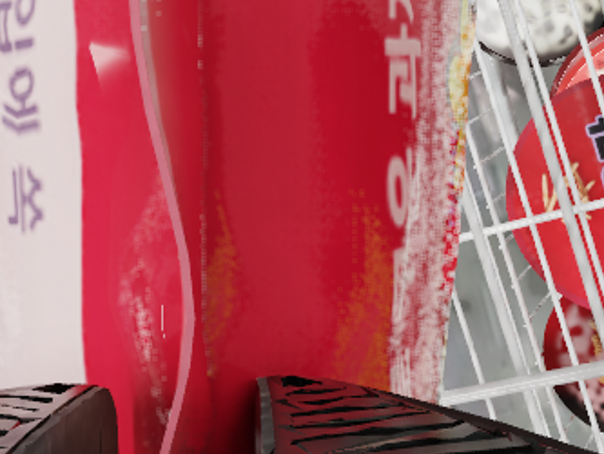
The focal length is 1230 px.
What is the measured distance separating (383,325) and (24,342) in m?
0.031

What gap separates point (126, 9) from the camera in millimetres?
94

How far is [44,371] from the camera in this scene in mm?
105

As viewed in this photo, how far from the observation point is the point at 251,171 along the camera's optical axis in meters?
0.092

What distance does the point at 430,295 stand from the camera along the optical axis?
0.121m

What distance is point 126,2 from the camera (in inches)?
3.69

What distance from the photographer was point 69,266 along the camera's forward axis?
101 mm

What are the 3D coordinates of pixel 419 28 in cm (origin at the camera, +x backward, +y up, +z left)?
(-11.3, 1.8, -1.1)

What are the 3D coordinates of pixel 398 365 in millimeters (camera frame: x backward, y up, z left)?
(-111, -13, -9)

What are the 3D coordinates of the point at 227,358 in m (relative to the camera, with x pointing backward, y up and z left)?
(-0.091, -0.010, 0.006)

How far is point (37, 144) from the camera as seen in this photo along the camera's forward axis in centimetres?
10.3

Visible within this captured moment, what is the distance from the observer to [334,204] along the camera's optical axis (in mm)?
100

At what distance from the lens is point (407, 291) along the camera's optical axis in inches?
4.47
